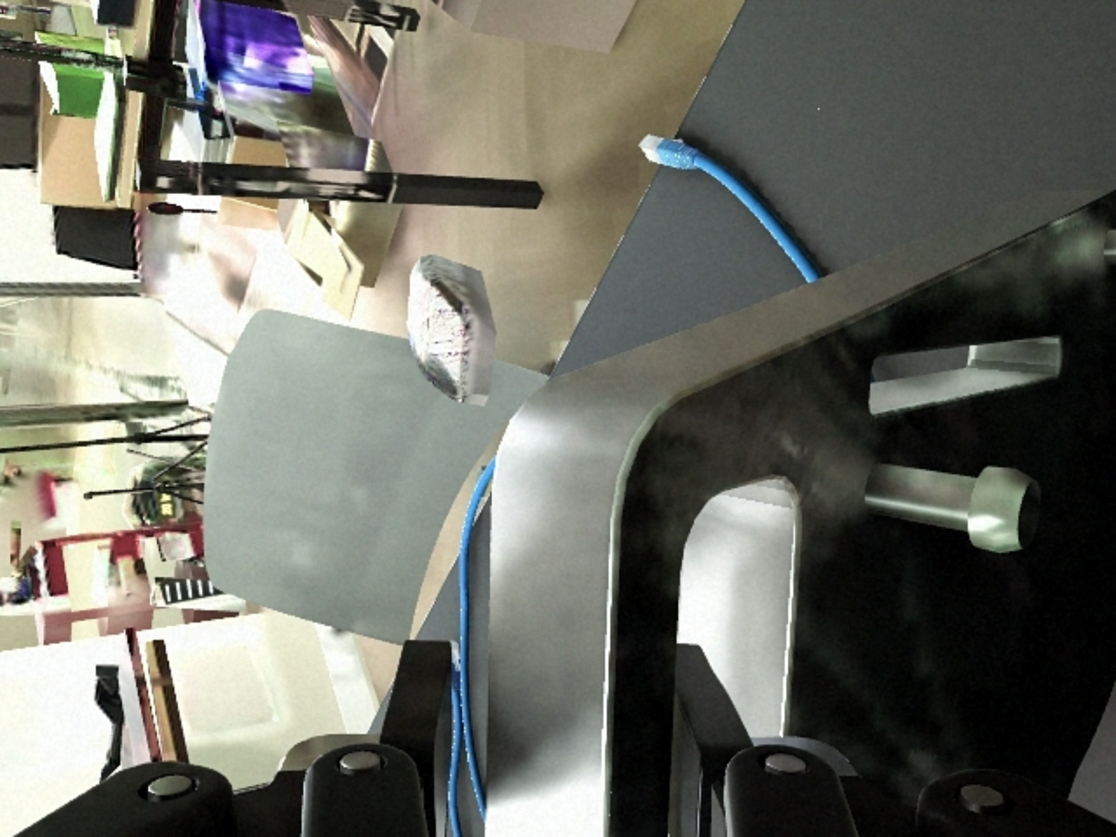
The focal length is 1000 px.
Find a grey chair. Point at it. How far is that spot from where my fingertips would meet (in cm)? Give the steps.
Where the fingertips would meet: pixel (551, 705), depth ≈ 15.2 cm
Grey chair: pixel (377, 464), depth ≈ 114.5 cm
Ahead = object depth − fingertip depth = 114.5 − 15.2 = 99.3 cm
Right of the fingertips ≈ -15.2 cm
Down from the fingertips ≈ 0.9 cm
Total distance = √(ahead² + right² + down²) = √(99.3² + (-15.2)² + 0.9²) = 100.5 cm
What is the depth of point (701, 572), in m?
0.159
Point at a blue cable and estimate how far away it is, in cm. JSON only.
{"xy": [464, 707], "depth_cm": 75.8}
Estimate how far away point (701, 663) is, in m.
0.141
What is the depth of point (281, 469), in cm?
115.3
